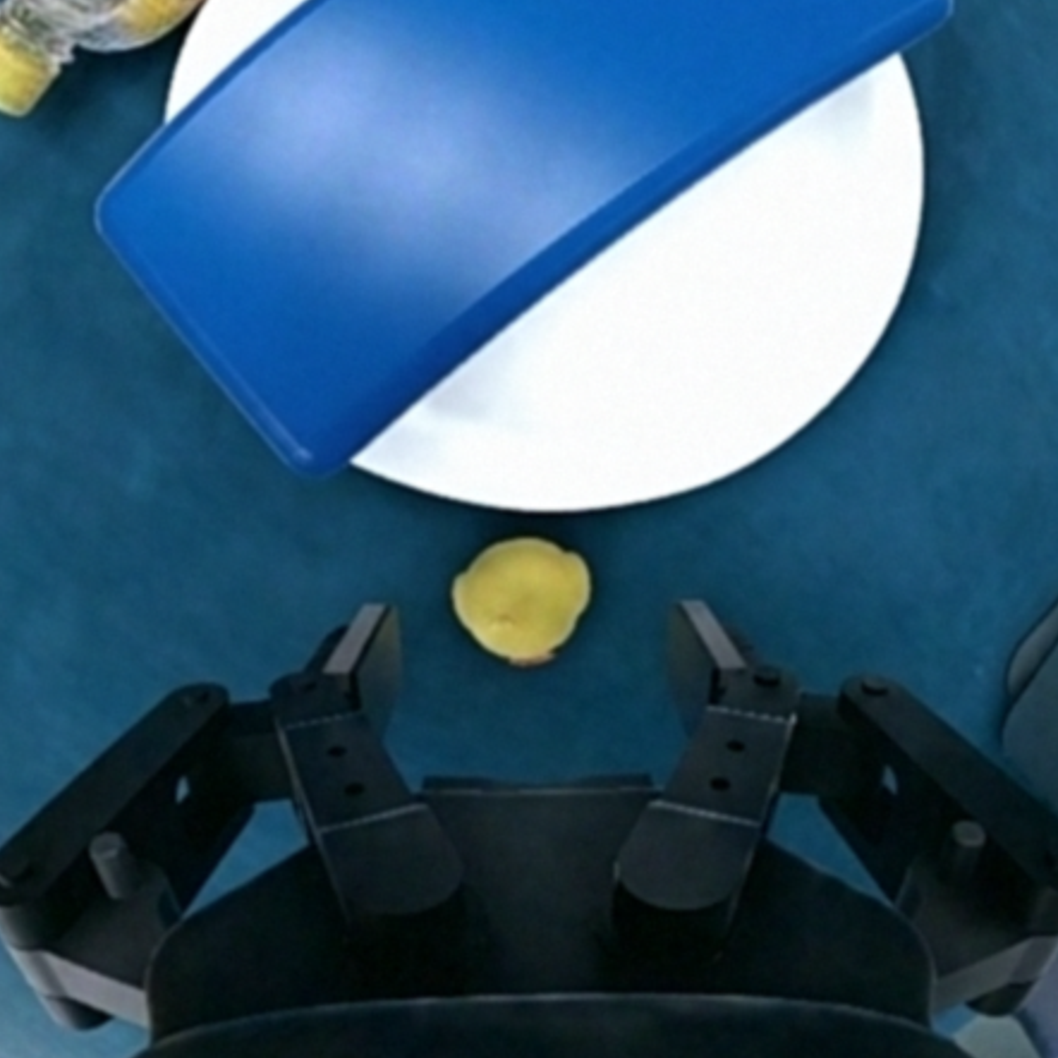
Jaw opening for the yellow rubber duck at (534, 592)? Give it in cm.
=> About 3.3 centimetres across.
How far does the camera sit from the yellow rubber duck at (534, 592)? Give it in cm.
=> Somewhere near 16.6 centimetres.
